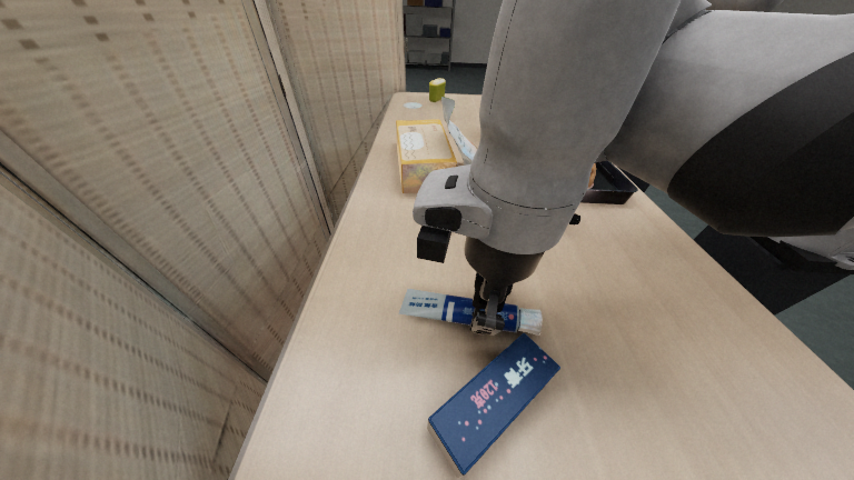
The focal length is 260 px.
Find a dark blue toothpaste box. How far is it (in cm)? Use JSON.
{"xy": [460, 436], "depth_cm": 22.7}
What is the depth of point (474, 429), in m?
0.230
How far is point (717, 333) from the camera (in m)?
0.350
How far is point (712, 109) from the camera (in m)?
0.126
